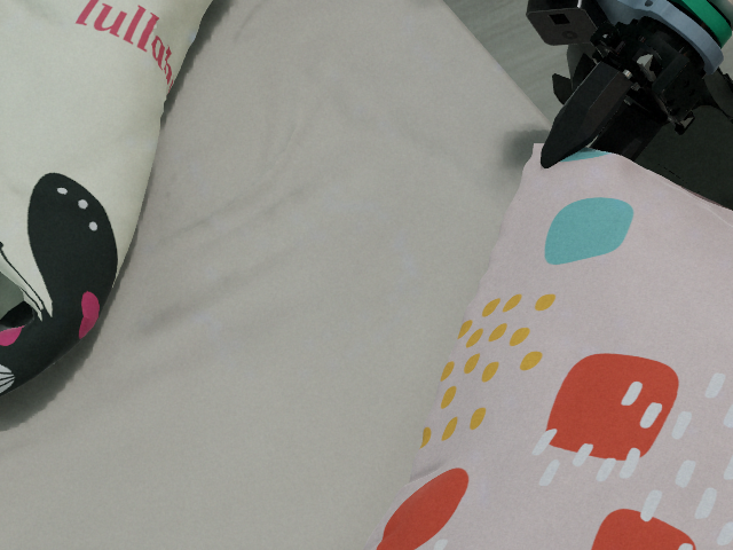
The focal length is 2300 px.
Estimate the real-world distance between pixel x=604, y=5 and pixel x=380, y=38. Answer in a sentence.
The real-world distance between pixel x=604, y=5 and pixel x=380, y=38 is approximately 0.23 m.
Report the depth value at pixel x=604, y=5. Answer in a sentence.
The distance from the camera to pixel x=604, y=5 comes out to 1.46 m.
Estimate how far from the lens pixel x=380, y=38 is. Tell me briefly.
Looking through the camera, pixel x=380, y=38 is about 1.64 m away.
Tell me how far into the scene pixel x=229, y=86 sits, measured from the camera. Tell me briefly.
Pixel x=229, y=86 lies at roughly 1.62 m from the camera.
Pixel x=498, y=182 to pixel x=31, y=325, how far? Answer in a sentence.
In the real scene, pixel x=498, y=182 and pixel x=31, y=325 are separated by 0.33 m, point to point.
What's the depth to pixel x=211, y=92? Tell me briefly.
The photo places pixel x=211, y=92 at a depth of 1.62 m.
